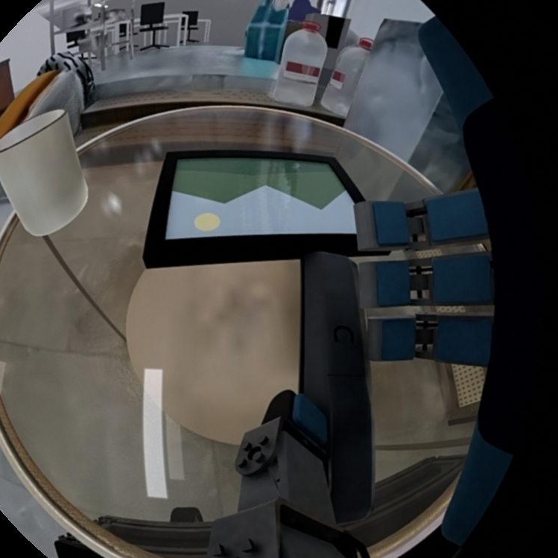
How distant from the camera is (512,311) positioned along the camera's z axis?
15 mm

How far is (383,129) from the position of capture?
2.276 ft

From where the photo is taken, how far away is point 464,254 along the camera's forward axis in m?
0.101

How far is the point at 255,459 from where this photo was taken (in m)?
0.067

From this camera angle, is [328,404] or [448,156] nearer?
[328,404]

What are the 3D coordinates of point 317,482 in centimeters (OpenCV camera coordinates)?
(1.4, 7.3, 6.9)

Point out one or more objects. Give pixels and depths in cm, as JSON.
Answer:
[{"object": "white mug", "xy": [23, 171], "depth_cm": 10.6}, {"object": "large water bottle", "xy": [298, 49], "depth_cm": 94.6}]

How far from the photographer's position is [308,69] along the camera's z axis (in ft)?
3.406

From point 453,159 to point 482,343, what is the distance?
0.784 metres

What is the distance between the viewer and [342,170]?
0.270m

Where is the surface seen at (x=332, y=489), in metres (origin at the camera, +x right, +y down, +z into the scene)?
(0.025, 0.098, 0.087)

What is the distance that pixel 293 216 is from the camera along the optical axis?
20.7 cm

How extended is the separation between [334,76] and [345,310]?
1.607m

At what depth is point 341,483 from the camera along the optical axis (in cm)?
8.9

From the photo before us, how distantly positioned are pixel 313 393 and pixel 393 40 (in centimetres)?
102.7

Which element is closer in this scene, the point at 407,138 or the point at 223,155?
the point at 223,155

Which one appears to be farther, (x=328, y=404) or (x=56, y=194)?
(x=56, y=194)

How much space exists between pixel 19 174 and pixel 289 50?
146.5cm
